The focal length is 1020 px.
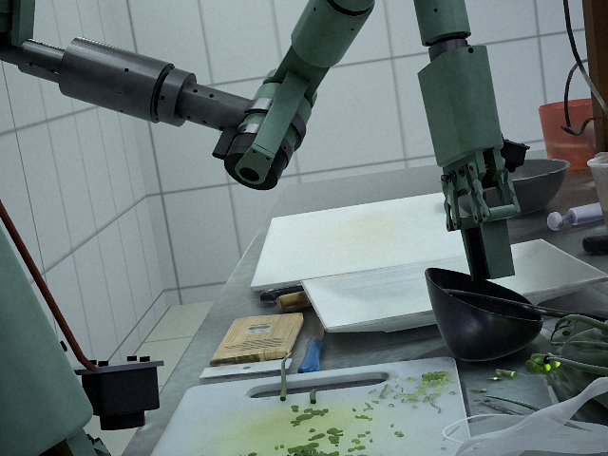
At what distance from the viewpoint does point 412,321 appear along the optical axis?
1.04 m

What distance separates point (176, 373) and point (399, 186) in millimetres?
1052

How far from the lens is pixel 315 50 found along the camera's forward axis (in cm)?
109.1

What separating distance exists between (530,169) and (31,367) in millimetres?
1440

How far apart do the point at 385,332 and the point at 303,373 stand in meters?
0.15

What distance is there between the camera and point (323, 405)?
0.87 m

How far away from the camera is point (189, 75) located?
3.911 feet

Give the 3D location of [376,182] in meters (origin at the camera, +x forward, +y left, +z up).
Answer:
(2.112, -0.150, 0.093)

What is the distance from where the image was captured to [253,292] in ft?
4.39

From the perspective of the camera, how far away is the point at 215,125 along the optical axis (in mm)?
1187

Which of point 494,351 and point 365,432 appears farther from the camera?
point 494,351

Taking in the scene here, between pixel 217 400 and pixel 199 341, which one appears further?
pixel 199 341

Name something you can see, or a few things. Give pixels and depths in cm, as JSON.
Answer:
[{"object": "small knife", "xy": [315, 337], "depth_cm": 107.9}]

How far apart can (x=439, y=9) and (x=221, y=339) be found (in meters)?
0.44

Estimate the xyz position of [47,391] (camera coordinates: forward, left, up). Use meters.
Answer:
(0.330, 0.082, -0.053)

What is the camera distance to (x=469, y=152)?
91.1 cm

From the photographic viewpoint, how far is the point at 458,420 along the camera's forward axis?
79.0 cm

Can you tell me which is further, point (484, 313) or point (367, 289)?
point (367, 289)
